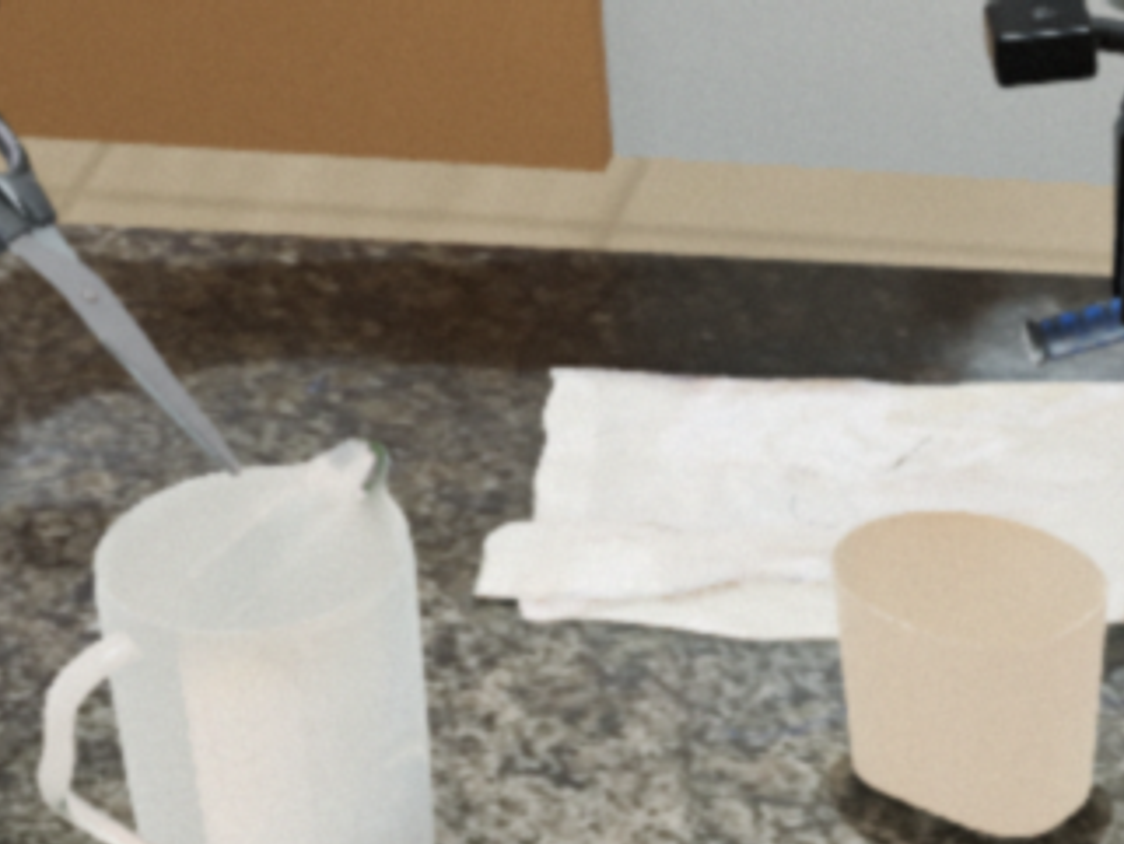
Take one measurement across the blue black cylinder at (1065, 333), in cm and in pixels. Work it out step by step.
Actual span: about 4.1 cm
Edge pixels: (1026, 345), (1120, 317)
Span in pixels = sqrt((1120 - 1026)^2 + (345 - 317)^2) = 98 px
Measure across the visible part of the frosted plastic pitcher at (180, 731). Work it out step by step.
Actual span: about 15.3 cm
Edge pixels: (45, 742), (426, 711)
Span in pixels = sqrt((426 - 45)^2 + (742 - 711)^2) = 382 px
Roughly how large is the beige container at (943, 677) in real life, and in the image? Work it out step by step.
Actual span: about 12.9 cm
Edge pixels: (947, 819), (975, 512)
Span in pixels = sqrt((975 - 947)^2 + (819 - 512)^2) = 308 px
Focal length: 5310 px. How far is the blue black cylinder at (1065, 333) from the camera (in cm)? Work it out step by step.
Distance from the camera = focal length * actual span / span in pixels = 5310 * 4.1 / 98 = 222.2 cm
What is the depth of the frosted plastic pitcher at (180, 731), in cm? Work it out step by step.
Distance from the camera = focal length * actual span / span in pixels = 5310 * 15.3 / 382 = 212.7 cm
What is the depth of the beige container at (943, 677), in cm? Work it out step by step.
Distance from the camera = focal length * actual span / span in pixels = 5310 * 12.9 / 308 = 222.4 cm
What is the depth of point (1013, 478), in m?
2.408
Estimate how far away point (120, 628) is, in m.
2.026
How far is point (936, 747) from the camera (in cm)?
217.2
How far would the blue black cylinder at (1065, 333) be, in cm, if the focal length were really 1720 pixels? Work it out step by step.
Distance from the camera = focal length * actual span / span in pixels = 1720 * 4.1 / 98 = 72.0 cm
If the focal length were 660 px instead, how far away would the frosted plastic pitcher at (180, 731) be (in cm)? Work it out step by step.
Distance from the camera = focal length * actual span / span in pixels = 660 * 15.3 / 382 = 26.4 cm
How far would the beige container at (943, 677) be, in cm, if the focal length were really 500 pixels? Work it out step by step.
Distance from the camera = focal length * actual span / span in pixels = 500 * 12.9 / 308 = 20.9 cm
